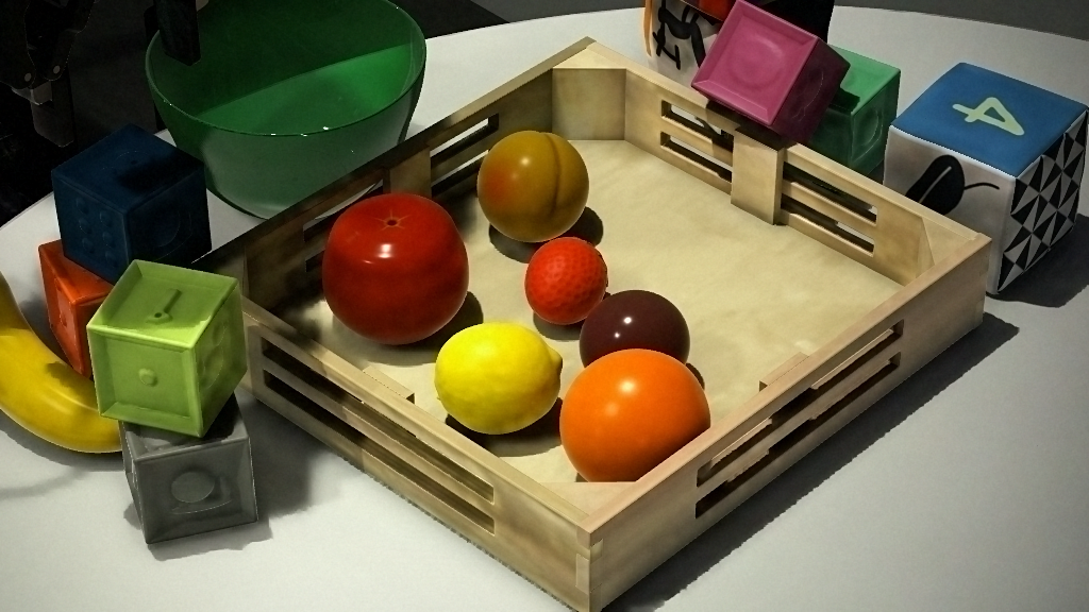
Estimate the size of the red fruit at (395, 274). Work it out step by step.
Real size ~ 7.7 cm
Endpoints: (395, 193), (395, 343)
Size in the image = 343 - 193 = 150 px
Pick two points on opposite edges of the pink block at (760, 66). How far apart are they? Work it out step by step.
Real size ~ 7.4 cm
Endpoints: (713, 42), (830, 102)
Size in the image = sqrt((830 - 713)**2 + (102 - 42)**2) = 131 px
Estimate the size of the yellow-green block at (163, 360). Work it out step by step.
Real size ~ 7.6 cm
Endpoints: (151, 426), (182, 267)
Size in the image = sqrt((182 - 151)**2 + (426 - 267)**2) = 162 px
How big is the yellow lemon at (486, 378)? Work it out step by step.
Real size ~ 6.1 cm
Endpoints: (433, 378), (560, 378)
Size in the image = 560 - 433 = 127 px
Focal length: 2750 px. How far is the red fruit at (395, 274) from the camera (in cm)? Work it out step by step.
Depth = focal length * real size / size in the image = 2750 * 7.7 / 150 = 141.2 cm
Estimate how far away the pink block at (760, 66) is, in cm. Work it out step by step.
Depth = focal length * real size / size in the image = 2750 * 7.4 / 131 = 155.3 cm
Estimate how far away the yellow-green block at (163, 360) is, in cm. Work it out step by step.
Depth = focal length * real size / size in the image = 2750 * 7.6 / 162 = 129.0 cm
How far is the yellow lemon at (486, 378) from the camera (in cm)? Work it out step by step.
Depth = focal length * real size / size in the image = 2750 * 6.1 / 127 = 132.1 cm
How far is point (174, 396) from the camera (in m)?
1.267
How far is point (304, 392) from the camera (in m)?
1.340
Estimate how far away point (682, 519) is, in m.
1.277
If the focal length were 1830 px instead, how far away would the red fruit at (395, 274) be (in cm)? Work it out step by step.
Depth = focal length * real size / size in the image = 1830 * 7.7 / 150 = 93.9 cm
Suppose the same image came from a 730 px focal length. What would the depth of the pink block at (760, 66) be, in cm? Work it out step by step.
Depth = focal length * real size / size in the image = 730 * 7.4 / 131 = 41.2 cm
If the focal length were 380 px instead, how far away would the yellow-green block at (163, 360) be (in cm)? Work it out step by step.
Depth = focal length * real size / size in the image = 380 * 7.6 / 162 = 17.8 cm
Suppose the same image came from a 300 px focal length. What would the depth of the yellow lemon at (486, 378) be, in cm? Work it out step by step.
Depth = focal length * real size / size in the image = 300 * 6.1 / 127 = 14.4 cm
